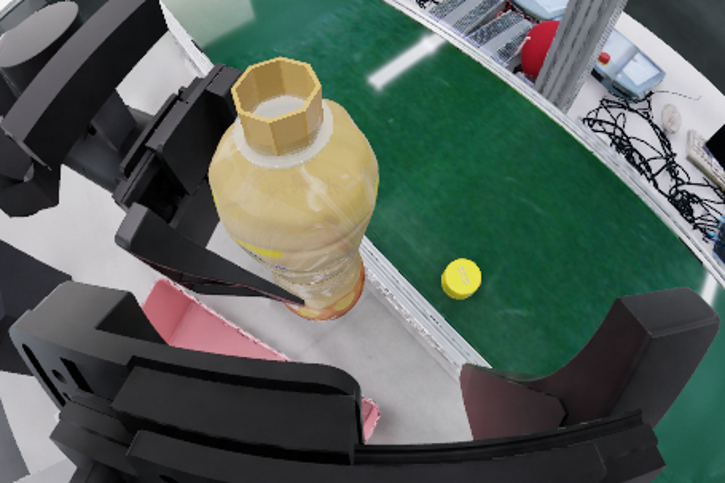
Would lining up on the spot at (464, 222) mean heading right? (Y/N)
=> Y.
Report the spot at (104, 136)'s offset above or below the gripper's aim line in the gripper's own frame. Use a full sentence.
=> In the eye-in-hand camera, the up/down gap between the gripper's aim and the spot at (104, 136) is 9.8 cm up.
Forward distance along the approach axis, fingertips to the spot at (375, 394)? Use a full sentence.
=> The forward offset of the spot at (375, 394) from the gripper's fingertips along the gripper's axis is 20.1 cm.
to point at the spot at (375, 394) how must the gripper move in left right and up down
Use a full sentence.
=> For a straight-on approach to the spot at (375, 394), shift the end effector 1.2 cm to the left and 28.3 cm down.
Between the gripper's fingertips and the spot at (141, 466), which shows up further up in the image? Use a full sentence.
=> In the image, the gripper's fingertips appear further up.
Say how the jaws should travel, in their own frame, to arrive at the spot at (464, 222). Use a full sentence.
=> The fingertips will meet the spot at (464, 222) after a gripper-frame move of 7.6 cm to the right, 2.3 cm down and 19.5 cm forward.
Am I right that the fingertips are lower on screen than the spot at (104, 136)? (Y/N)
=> Y.
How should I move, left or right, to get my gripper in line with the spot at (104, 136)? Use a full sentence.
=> To line up with the spot at (104, 136), the gripper must shift left.
